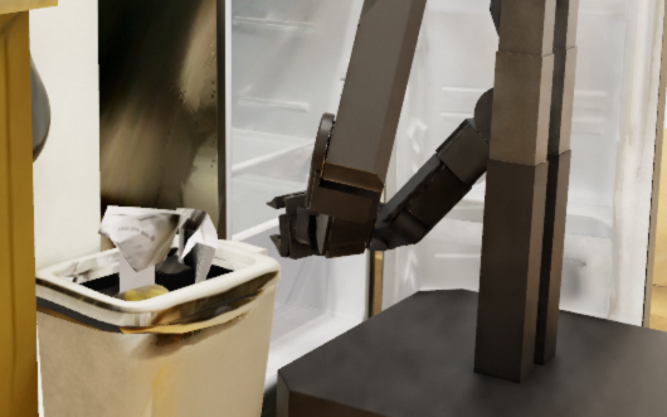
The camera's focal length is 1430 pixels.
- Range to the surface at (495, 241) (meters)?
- 2.22 m
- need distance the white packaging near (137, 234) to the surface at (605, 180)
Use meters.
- 0.91 m
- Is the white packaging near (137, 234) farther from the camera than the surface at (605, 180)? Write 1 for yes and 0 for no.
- 0
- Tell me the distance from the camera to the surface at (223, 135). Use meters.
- 2.34 m
